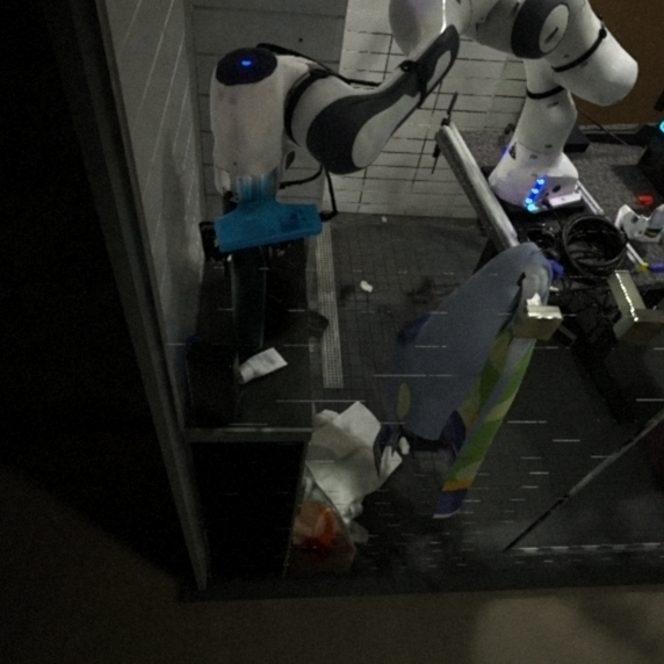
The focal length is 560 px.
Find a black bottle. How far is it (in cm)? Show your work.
Position in the image: (223, 398)
Edge pixels: (188, 378), (238, 378)
Size in the image = 238 − 188 = 50 px
Physical size ≈ 7.4 cm
Distance = focal length × physical size ÷ size in the image = 560 × 7.4 ÷ 50 = 82.9 cm
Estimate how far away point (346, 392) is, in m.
2.02
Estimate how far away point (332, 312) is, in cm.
224.2
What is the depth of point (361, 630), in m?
1.57
